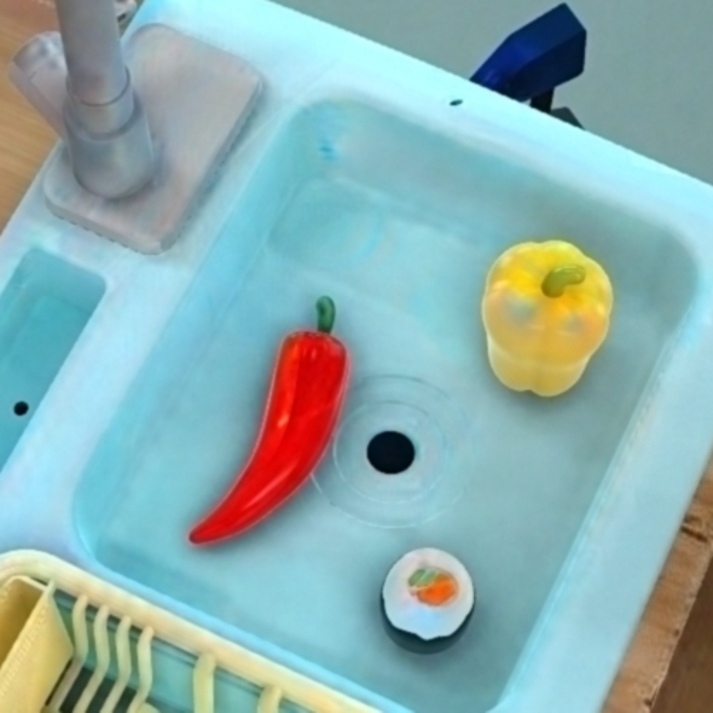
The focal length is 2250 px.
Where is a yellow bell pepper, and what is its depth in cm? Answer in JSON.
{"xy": [545, 293], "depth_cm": 79.7}
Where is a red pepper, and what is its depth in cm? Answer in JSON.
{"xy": [308, 412], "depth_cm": 81.6}
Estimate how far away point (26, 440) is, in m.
0.774
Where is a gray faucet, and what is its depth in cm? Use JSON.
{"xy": [175, 96], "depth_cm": 82.3}
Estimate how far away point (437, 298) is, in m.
0.863
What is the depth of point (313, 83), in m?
0.836
